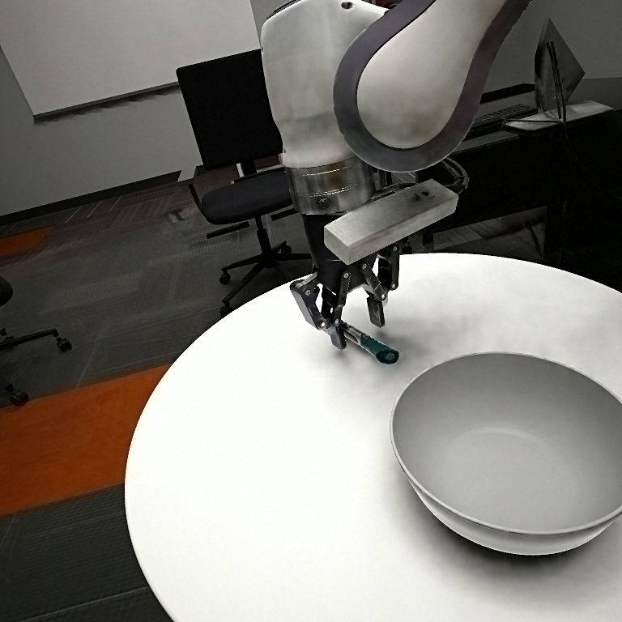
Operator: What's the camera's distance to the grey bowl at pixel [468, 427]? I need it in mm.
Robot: Somewhere near 408 mm.
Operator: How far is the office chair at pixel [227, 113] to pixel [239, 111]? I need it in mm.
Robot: That's roughly 57 mm.
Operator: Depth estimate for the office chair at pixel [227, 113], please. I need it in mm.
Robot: Roughly 2205 mm.
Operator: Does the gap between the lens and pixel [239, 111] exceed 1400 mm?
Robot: yes
